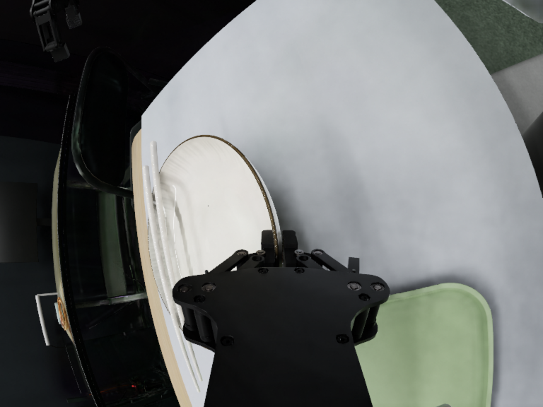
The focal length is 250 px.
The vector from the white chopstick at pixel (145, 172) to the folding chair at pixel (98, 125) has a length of 16.8 in.
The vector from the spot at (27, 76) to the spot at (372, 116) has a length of 54.5 in.
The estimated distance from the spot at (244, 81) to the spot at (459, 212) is 10.0 in.
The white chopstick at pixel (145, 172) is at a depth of 9.8 in.
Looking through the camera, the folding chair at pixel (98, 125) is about 20.1 in away.
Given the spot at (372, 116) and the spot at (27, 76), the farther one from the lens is the spot at (27, 76).
